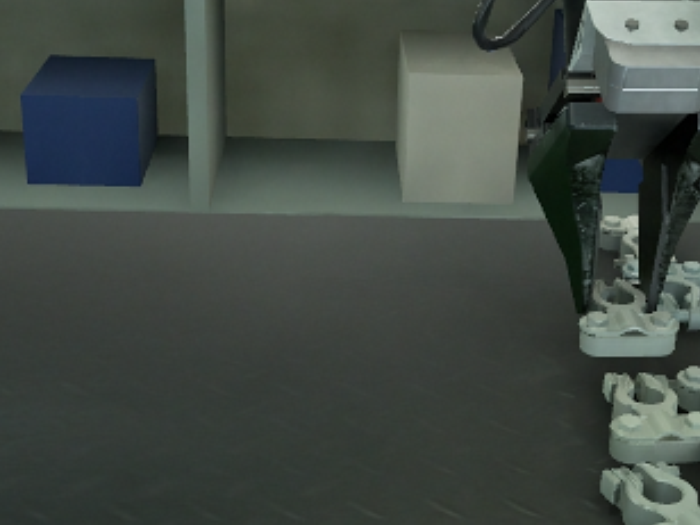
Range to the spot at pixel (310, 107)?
The spot at pixel (310, 107) sits about 2.5 meters away.
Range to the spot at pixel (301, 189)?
The spot at pixel (301, 189) sits about 2.3 meters away.
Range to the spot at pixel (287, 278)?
The spot at pixel (287, 278) sits about 0.7 meters away.
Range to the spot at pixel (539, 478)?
The spot at pixel (539, 478) sits about 0.6 meters away.
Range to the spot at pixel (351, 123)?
The spot at pixel (351, 123) sits about 2.5 meters away.
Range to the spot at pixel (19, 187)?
The spot at pixel (19, 187) sits about 2.2 meters away.
